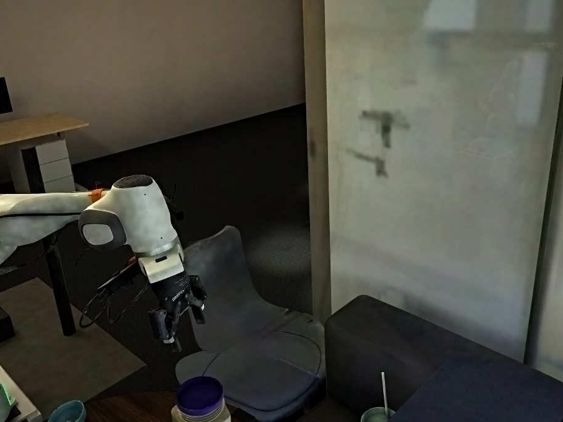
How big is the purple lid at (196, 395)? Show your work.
Real size ≈ 9.8 cm
Edges: (175, 395), (223, 395)
Size in pixels = 223 - 175 = 48 px
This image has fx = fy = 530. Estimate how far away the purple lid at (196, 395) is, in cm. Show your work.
Depth = focal length × real size / size in pixels = 530 × 9.8 / 48 = 108.2 cm
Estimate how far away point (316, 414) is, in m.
2.122
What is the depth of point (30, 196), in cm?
110.0
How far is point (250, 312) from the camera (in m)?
2.615
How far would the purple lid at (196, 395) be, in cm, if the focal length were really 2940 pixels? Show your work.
Depth = focal length × real size / size in pixels = 2940 × 9.8 / 48 = 600.3 cm
